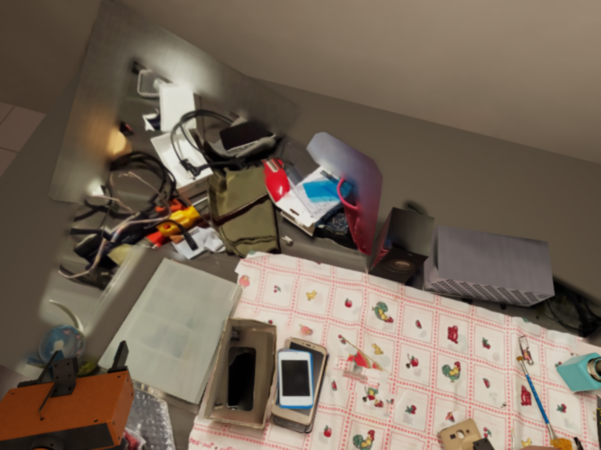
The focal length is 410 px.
Question: So how far is the beige phone at (x=317, y=351) from pixel (x=464, y=425)?
Answer: Roughly 12.1 inches

Question: 50 inches — is the beige phone at (x=317, y=351) closer than that to the camera?
Answer: Yes

Question: What depth does the camera see pixel (x=115, y=114) at?
Answer: Roughly 41.8 inches

Question: How far does the grey box at (x=508, y=256) sit from pixel (x=323, y=35)?
Answer: Roughly 30.3 inches

Question: At what distance from the camera does the dark phone at (x=236, y=393) appear?
Answer: Roughly 30.9 inches

Question: Find the real distance, not the image one, between the teal bottle at (x=577, y=373) and the dark phone at (x=236, y=393).
Answer: Roughly 26.0 inches

